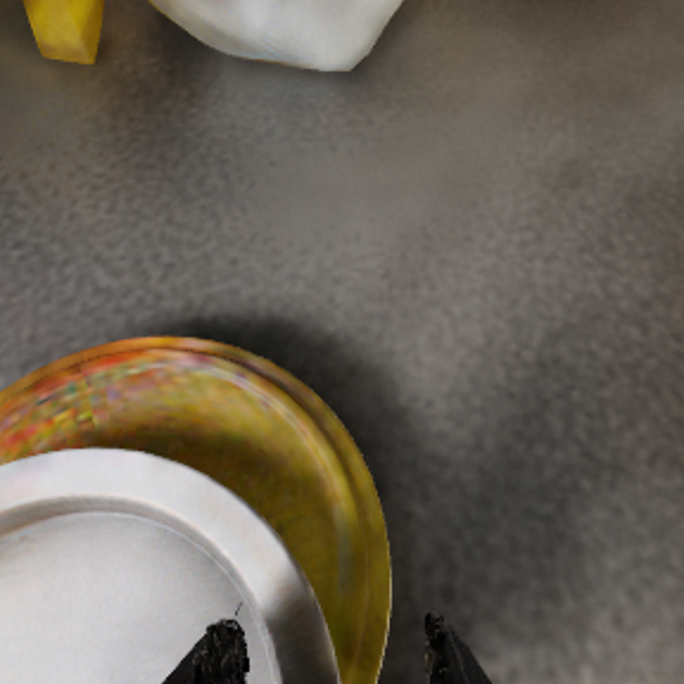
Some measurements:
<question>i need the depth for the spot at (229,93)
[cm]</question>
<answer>22.0</answer>
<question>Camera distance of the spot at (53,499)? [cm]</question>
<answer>12.4</answer>
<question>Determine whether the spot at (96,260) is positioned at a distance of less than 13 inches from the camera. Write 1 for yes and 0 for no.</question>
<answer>1</answer>
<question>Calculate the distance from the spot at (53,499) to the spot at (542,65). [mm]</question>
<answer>225</answer>
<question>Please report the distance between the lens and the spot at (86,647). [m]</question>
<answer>0.119</answer>
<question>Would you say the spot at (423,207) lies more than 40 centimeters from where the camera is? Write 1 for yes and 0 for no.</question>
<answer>0</answer>
